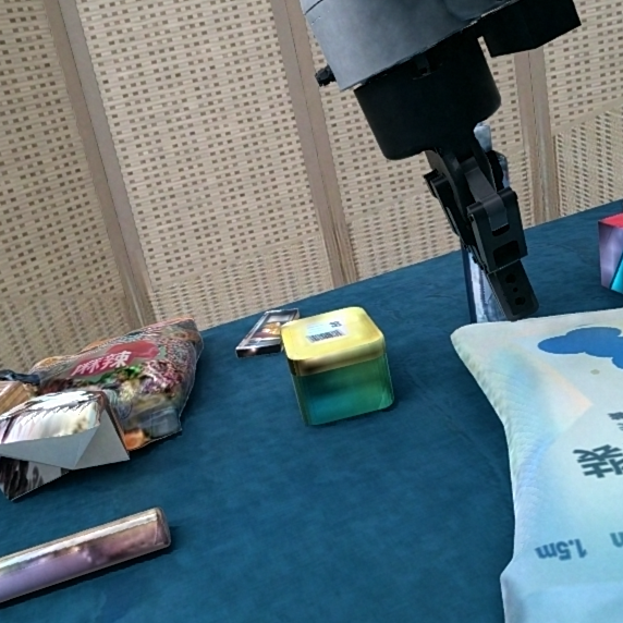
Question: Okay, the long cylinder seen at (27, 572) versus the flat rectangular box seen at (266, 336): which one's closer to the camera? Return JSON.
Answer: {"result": "long cylinder"}

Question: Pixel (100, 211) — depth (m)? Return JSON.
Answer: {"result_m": 1.428}

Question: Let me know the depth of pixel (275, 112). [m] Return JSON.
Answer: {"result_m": 1.461}

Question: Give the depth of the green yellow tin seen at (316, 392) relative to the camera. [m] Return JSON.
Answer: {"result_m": 0.488}

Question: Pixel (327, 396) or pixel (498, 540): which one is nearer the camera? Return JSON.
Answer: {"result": "pixel (498, 540)"}

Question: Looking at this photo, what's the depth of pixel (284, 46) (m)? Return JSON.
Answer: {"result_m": 1.419}

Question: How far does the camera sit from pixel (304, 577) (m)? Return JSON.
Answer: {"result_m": 0.361}

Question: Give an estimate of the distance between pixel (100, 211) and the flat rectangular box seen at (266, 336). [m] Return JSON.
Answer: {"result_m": 0.896}

